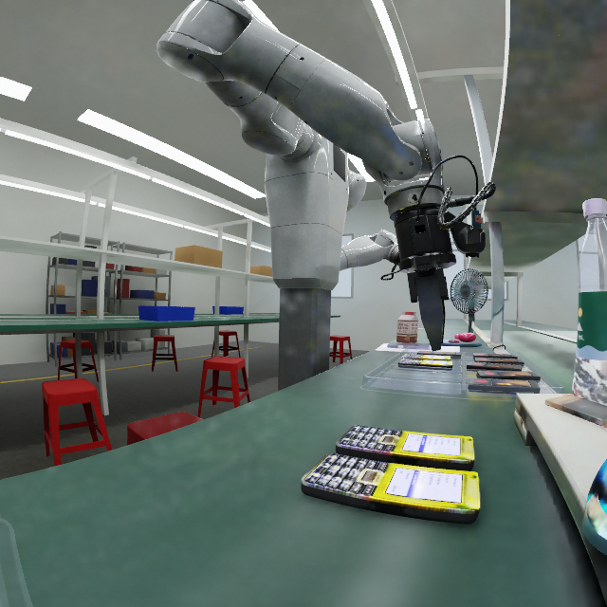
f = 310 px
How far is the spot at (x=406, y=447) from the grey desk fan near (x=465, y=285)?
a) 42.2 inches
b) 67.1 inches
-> a)
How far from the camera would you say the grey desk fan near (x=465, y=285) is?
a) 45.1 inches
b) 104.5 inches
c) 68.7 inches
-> a)
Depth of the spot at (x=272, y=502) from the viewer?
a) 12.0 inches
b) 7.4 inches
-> b)
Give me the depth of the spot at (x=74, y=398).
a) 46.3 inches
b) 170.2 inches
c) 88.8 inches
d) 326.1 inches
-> a)
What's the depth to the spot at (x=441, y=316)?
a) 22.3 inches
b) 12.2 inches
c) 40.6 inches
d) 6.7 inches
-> b)
